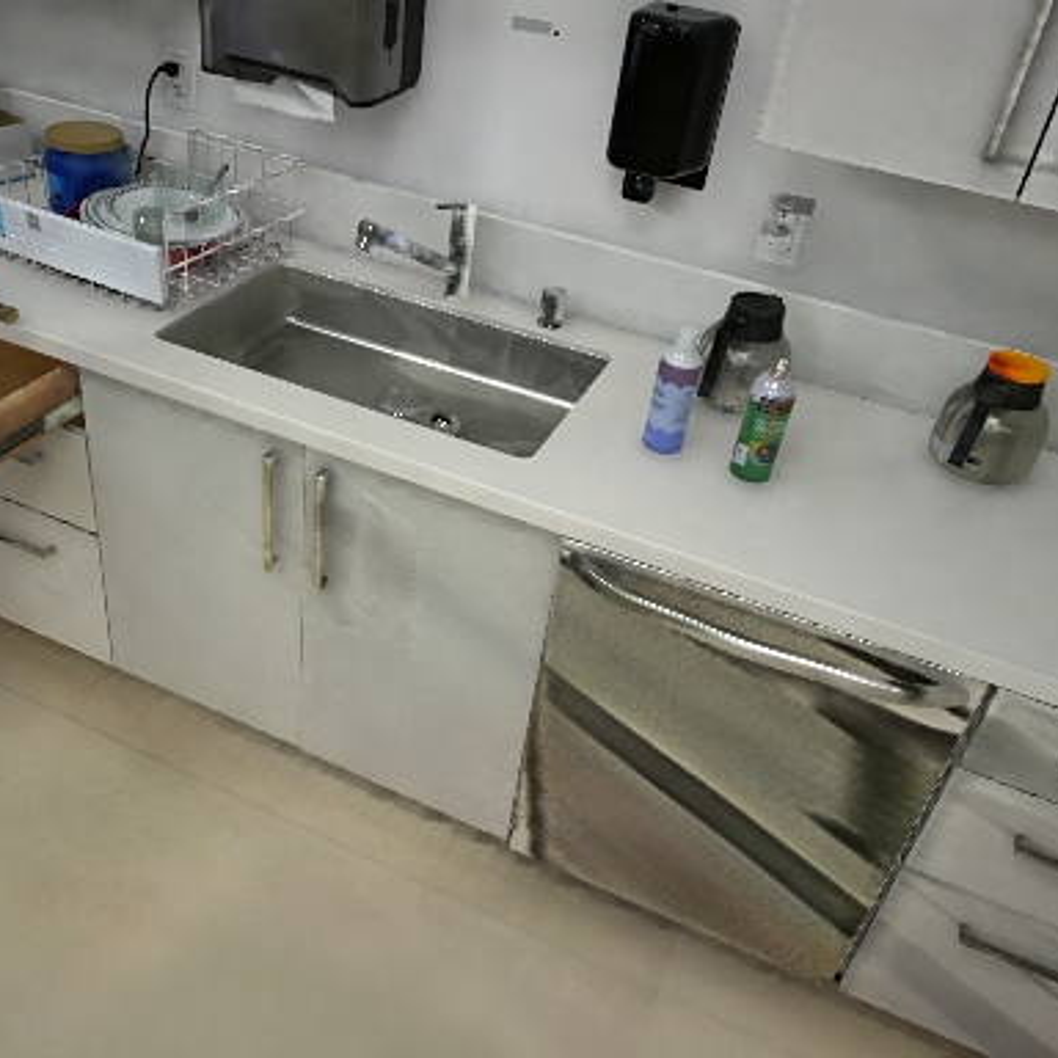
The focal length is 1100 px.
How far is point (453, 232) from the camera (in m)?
2.03
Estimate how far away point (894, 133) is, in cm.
142.0
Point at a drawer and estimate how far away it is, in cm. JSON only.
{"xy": [1053, 750], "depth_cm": 143.1}
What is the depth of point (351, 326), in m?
2.20
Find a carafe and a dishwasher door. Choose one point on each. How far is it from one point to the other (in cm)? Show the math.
Carafe: pixel (976, 444), depth ≈ 170.3 cm
Dishwasher door: pixel (706, 753), depth ≈ 170.7 cm
Gap in the image plane ≈ 63.6 cm
Depth gap = 170.7 - 170.3 = 0.4 cm
Straight-line distance = sqrt(gap in the image plane^2 + depth gap^2) = sqrt(63.6^2 + 0.4^2) = 63.6 cm
